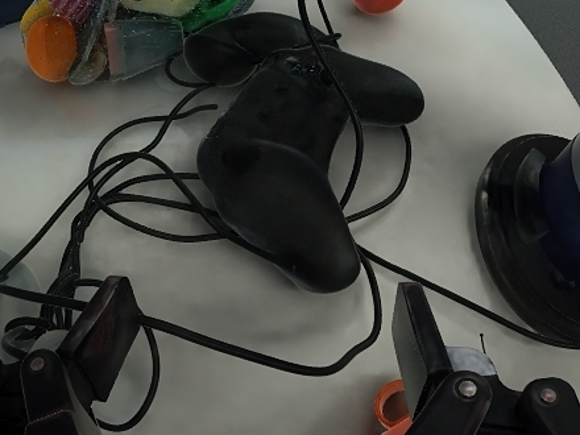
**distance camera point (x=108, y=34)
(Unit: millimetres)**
234 millimetres

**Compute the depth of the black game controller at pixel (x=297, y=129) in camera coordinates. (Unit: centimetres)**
19.5 centimetres

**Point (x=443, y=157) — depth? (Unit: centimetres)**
24.0 centimetres

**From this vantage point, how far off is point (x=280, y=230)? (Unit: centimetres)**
17.4 centimetres

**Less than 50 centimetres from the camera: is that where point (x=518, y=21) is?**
Yep

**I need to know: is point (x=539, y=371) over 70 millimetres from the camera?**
Yep

